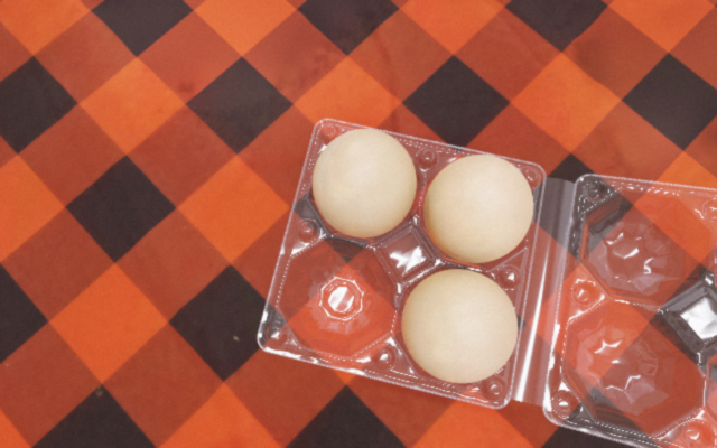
Say the depth of the egg at column 462, row 199. [m] Answer in JSON.
=> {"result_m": 0.167}
Give me the range from the camera to point column 167, row 178. [m] Answer in JSON.
=> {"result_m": 0.236}
Tell me the distance from the viewpoint to point column 243, row 10. [m] Answer in JSON.
=> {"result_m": 0.256}
I want the depth gap: how far behind point column 360, row 210 is point column 83, row 225 (m)? Answer in JSON.
=> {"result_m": 0.060}
How far from the camera would you say point column 29, row 329 is (m)? Answer in JSON.
=> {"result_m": 0.221}
Please compute the straight-line distance between the egg at column 462, row 199 and point column 174, row 36. [m] Answer in JSON.
=> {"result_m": 0.189}
What depth does the camera see point column 174, row 36 at (m)? Answer in JSON.
=> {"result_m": 0.253}
What's the distance to point column 301, row 139 from the camera position (m)? Answer in JSON.
=> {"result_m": 0.240}
